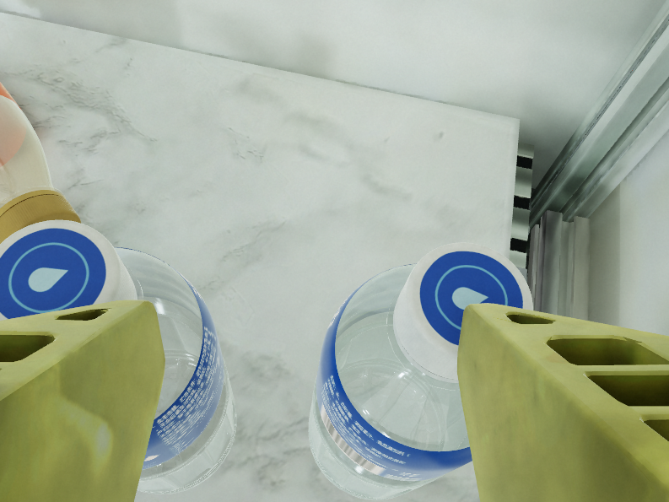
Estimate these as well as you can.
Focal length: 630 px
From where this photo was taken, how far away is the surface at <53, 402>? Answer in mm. ~65 millimeters
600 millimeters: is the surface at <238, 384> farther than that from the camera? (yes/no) No
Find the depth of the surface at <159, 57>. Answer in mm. ~391 millimeters
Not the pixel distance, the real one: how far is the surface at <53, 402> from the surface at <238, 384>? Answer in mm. ~247 millimeters
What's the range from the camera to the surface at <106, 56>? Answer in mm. ~388 millimeters
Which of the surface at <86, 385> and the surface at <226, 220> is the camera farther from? The surface at <226, 220>
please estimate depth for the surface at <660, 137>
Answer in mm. ~342 millimeters
